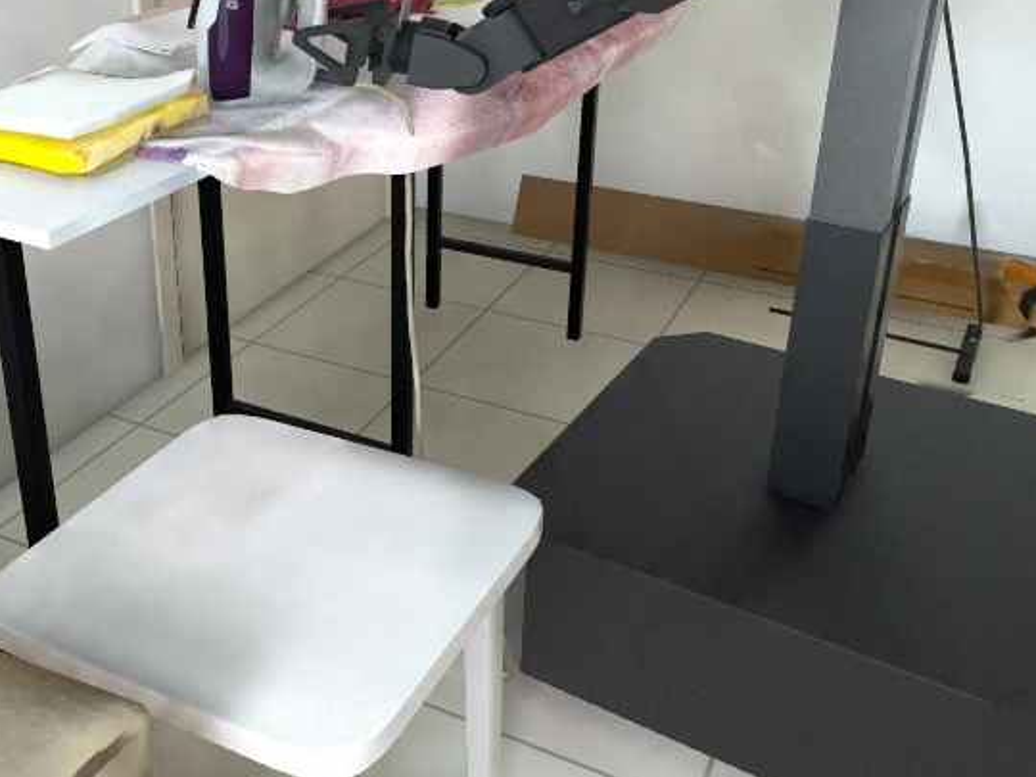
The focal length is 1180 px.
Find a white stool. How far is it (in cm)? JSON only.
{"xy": [325, 609], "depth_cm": 103.9}
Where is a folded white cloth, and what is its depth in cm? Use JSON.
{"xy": [83, 93], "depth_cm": 113.4}
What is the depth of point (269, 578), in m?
1.08
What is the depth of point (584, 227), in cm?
223.1
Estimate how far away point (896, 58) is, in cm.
118.1
